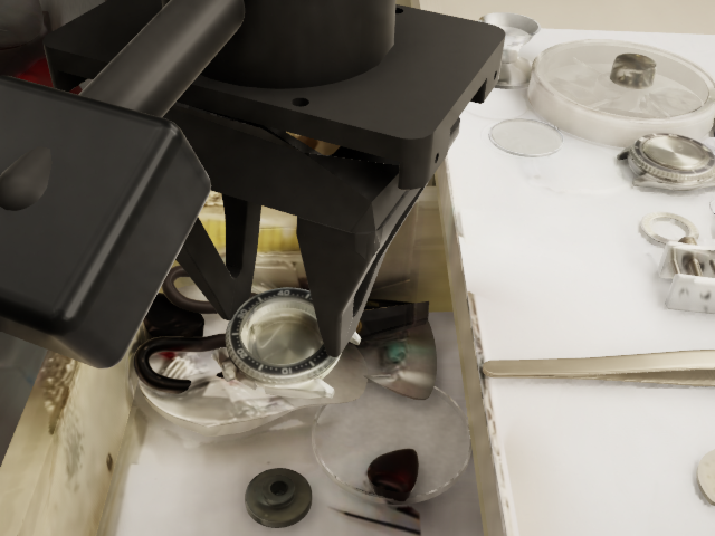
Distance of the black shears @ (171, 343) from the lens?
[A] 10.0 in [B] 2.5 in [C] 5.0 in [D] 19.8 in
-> [D]
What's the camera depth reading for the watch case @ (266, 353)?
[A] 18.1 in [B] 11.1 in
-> [B]
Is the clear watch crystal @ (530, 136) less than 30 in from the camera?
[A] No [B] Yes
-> [B]
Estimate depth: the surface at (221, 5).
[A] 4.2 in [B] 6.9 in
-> [B]
